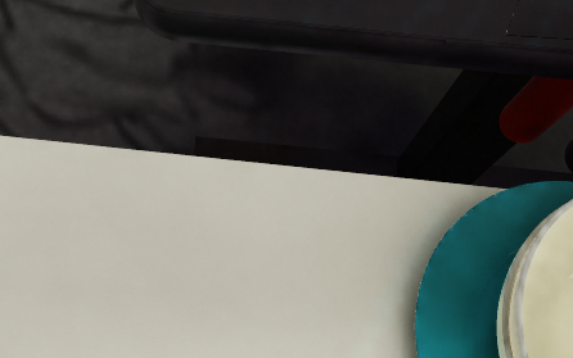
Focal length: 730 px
### How far off is the spot at 540,75 from whoever took this picture?
0.263 m or so.

### depth from camera for the spot at 172,245
Roughly 0.231 m.

### what is distance between the spot at 80,75 and the spot at 16,93
Somewhere around 0.096 m.

### How far is the spot at 16,93 from where the picture was taken?
That's 1.068 m.

### The spot at 104,85 or the spot at 139,297: which one is farther away from the camera?
The farther one is the spot at 104,85.

### How far is the spot at 335,199 from where the picture was taken?
I'd estimate 0.241 m.

### Compute the depth of the spot at 80,75 in camera coordinates.
That's 1.088 m.

